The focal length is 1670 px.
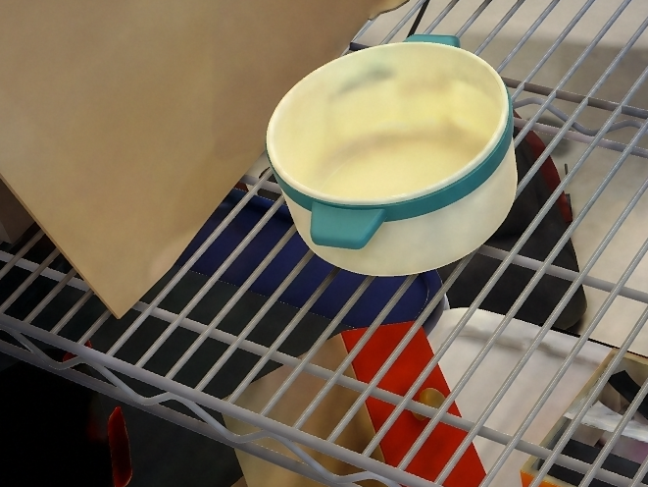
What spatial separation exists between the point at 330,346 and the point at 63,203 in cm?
22.5

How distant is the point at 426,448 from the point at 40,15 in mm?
357

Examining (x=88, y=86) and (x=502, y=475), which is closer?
(x=88, y=86)

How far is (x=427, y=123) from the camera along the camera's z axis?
2.998ft

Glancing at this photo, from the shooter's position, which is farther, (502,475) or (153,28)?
(502,475)

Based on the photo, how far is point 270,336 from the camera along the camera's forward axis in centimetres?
138.5

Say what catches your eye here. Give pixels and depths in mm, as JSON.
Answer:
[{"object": "cream container", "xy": [432, 162], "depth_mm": 899}]

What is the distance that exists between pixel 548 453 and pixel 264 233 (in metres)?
0.77

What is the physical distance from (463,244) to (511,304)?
890 millimetres

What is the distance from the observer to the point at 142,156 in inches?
34.90

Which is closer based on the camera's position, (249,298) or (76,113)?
(76,113)

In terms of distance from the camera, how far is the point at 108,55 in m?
0.88

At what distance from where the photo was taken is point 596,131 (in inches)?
36.42

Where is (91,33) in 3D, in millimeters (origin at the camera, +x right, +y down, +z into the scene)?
(-122, -110, 874)

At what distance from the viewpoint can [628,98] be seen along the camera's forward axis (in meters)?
0.91

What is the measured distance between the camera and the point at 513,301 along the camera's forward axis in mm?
1711

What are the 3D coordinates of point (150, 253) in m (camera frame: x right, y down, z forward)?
(-0.092, 0.005, 0.879)

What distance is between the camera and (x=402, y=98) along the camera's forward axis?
907 millimetres
